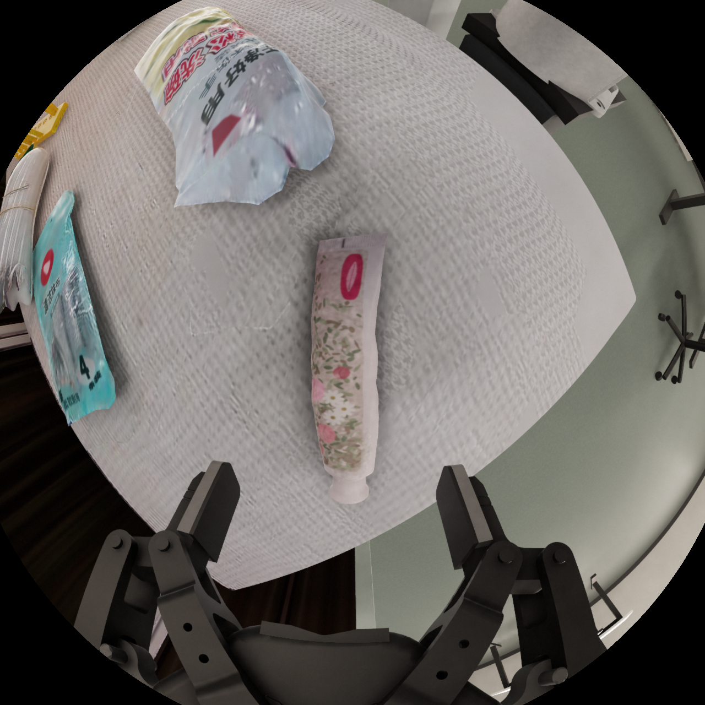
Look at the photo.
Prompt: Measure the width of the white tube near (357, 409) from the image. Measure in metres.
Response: approximately 0.044 metres

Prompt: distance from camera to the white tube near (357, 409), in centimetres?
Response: approximately 17.3 centimetres

